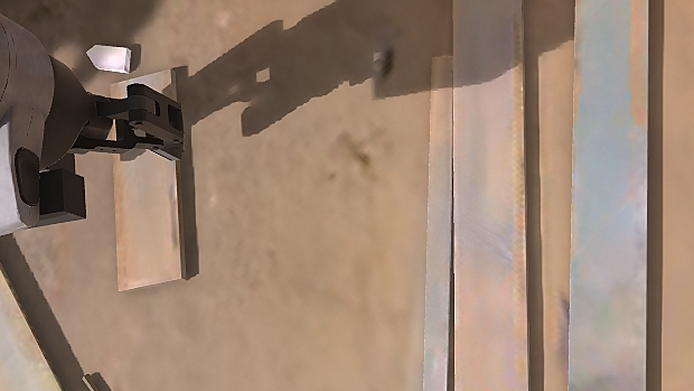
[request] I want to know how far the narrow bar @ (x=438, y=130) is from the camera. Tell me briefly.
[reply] In this image, the depth of the narrow bar @ (x=438, y=130) is roughly 80.2 centimetres.
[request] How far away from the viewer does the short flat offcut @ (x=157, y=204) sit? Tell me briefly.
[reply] Looking through the camera, the short flat offcut @ (x=157, y=204) is about 85.1 centimetres away.
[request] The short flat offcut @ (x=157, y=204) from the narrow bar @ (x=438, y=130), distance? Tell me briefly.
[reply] The distance of the short flat offcut @ (x=157, y=204) from the narrow bar @ (x=438, y=130) is about 21.4 centimetres.
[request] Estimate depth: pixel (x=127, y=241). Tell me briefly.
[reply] The distance from the camera to pixel (x=127, y=241) is 85.2 centimetres.
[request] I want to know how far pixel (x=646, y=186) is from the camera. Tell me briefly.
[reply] From the lens, pixel (x=646, y=186) is about 74.6 centimetres away.
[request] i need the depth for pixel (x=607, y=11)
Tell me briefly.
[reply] The range from the camera to pixel (x=607, y=11) is 77.9 centimetres.
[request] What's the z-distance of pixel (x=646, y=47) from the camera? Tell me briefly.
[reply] In camera coordinates, pixel (x=646, y=47) has a depth of 76.5 centimetres.
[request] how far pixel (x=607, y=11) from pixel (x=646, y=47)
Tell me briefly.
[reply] A string stretched from pixel (x=607, y=11) to pixel (x=646, y=47) would measure 3.7 centimetres.
